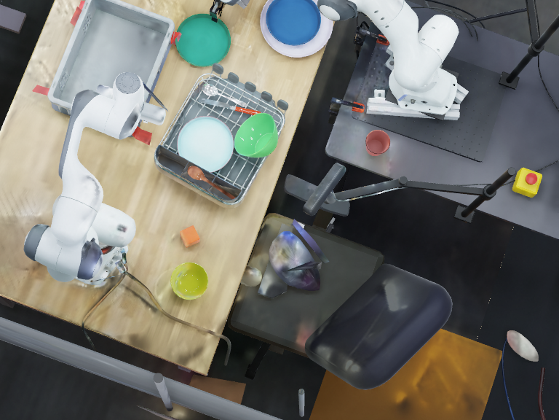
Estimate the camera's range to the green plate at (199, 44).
4.54 m

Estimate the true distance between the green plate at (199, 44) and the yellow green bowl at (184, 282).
0.80 m

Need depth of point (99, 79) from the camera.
4.49 m

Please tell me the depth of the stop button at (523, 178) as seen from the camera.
4.41 m

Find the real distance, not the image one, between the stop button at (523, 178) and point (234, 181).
0.94 m

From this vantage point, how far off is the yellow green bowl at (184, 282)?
4.39 m

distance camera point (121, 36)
4.52 m

